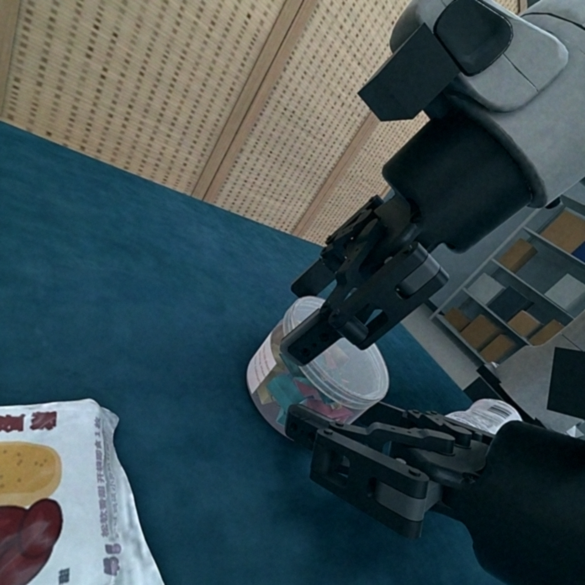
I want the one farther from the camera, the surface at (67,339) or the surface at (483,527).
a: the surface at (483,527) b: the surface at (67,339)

b

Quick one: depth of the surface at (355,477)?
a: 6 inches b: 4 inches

a

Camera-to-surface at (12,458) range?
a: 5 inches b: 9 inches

a

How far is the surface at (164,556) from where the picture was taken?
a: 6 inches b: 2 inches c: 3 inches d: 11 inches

a

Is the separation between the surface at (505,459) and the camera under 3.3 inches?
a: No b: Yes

a

